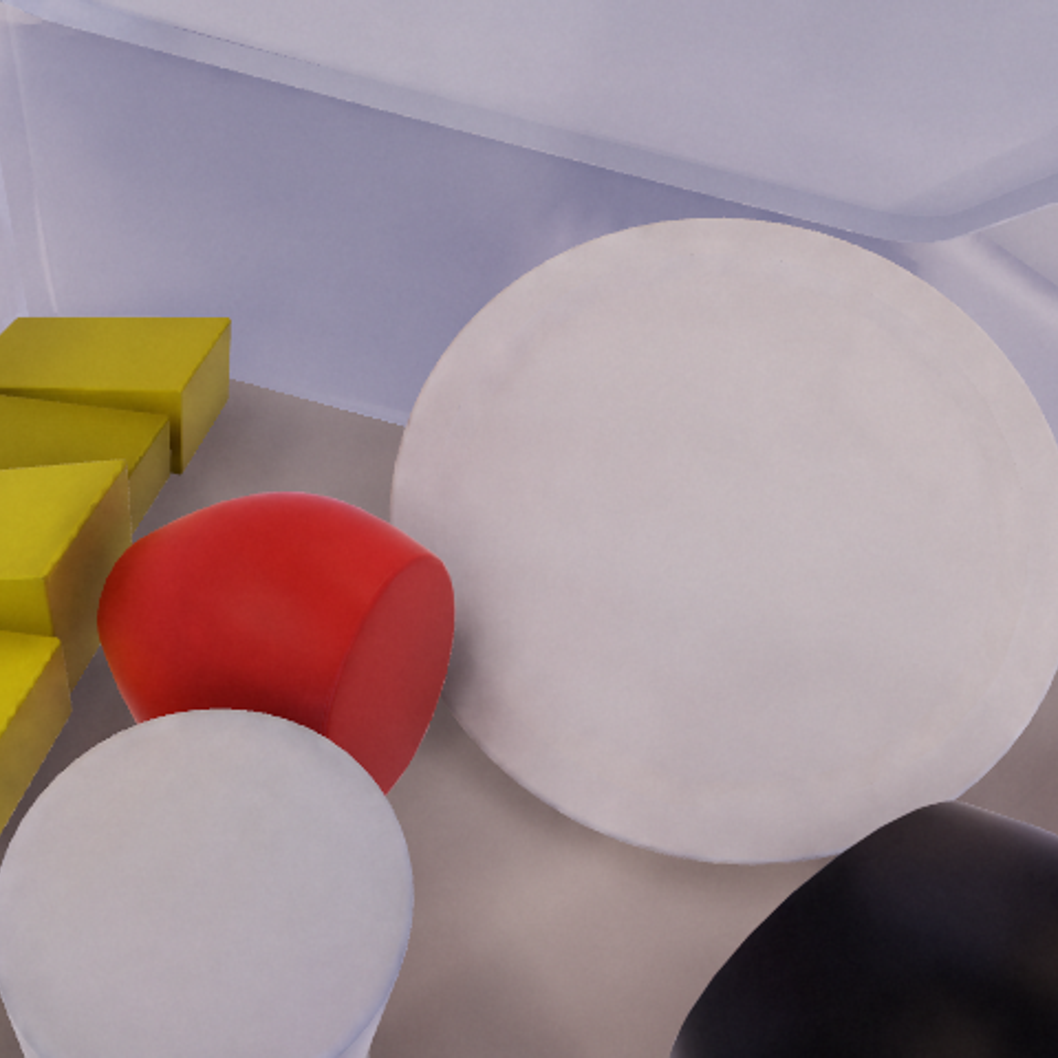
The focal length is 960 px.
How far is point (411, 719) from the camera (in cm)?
14.2
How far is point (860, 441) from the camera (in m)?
0.165
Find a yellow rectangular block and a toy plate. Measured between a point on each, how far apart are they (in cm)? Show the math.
Yellow rectangular block: pixel (186, 353), depth ~ 18.6 cm
Toy plate: pixel (759, 547), depth ~ 16.1 cm
Gap across the image ~ 10.9 cm
Depth gap = 18.6 - 16.1 = 2.5 cm
Straight-line distance = sqrt(gap across the image**2 + depth gap**2) = sqrt(10.9**2 + 2.5**2) = 11.2 cm
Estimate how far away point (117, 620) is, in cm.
13.2
